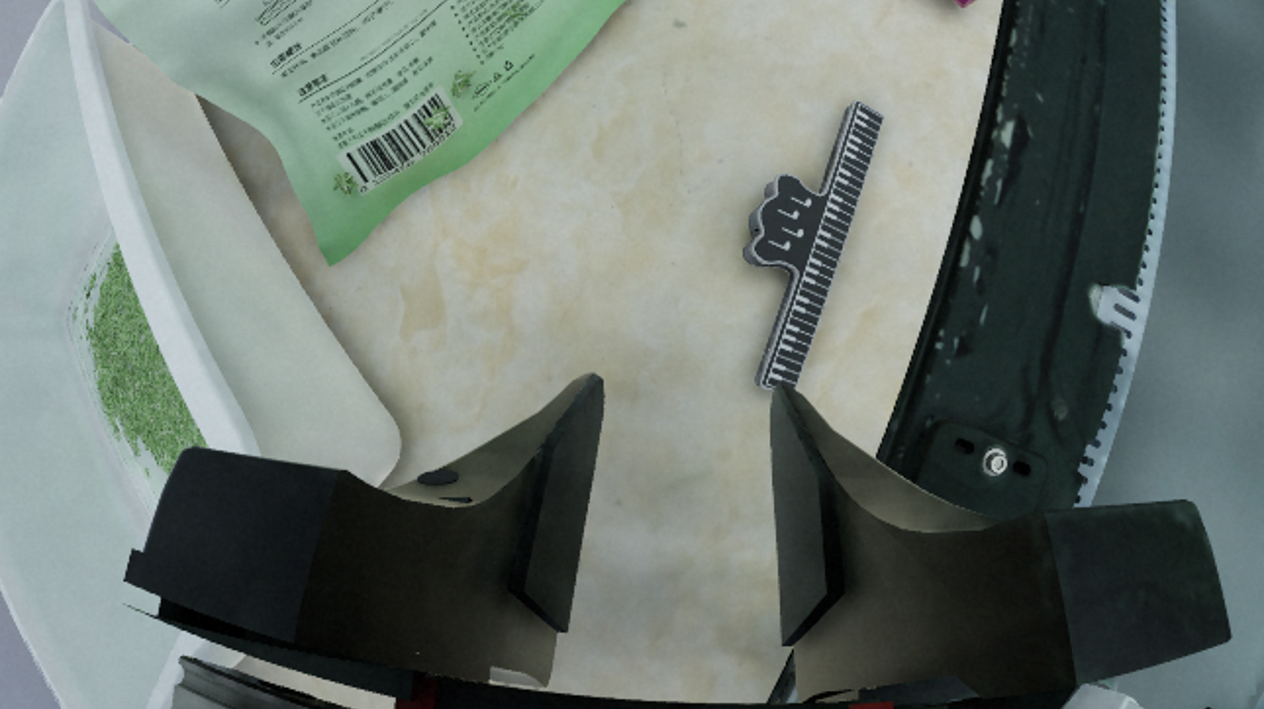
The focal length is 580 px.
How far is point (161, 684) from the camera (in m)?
0.145
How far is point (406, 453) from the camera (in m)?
0.284
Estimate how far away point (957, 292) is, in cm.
26.2
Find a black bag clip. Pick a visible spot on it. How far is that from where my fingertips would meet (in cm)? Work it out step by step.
Where the fingertips would meet: pixel (687, 369), depth ≈ 14.6 cm
Black bag clip: pixel (816, 224), depth ≈ 25.2 cm
Ahead = object depth - fingertip depth = 25.2 - 14.6 = 10.6 cm
Right of the fingertips ≈ 5.8 cm
Down from the fingertips ≈ -7.1 cm
Straight-line distance = sqrt(ahead^2 + right^2 + down^2) = sqrt(10.6^2 + 5.8^2 + (-7.1)^2) = 14.0 cm
